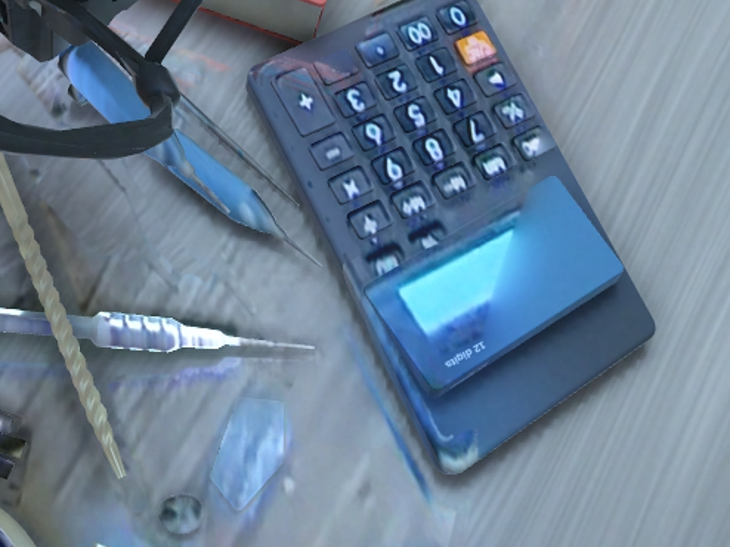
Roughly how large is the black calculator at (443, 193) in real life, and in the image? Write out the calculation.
Physical size ≈ 16.6 cm
Edge pixels: (356, 19), (551, 407)
Size in the image = √((551 − 356)² + (407 − 19)²) = 434 px
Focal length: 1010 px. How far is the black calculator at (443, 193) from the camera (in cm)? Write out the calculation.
Distance from the camera = focal length × physical size ÷ size in the image = 1010 × 16.6 ÷ 434 = 38.6 cm
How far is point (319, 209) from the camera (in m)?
0.378
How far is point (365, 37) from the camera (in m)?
0.402
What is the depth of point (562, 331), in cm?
38.0
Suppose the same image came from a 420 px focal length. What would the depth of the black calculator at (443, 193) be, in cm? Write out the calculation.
Distance from the camera = focal length × physical size ÷ size in the image = 420 × 16.6 ÷ 434 = 16.1 cm
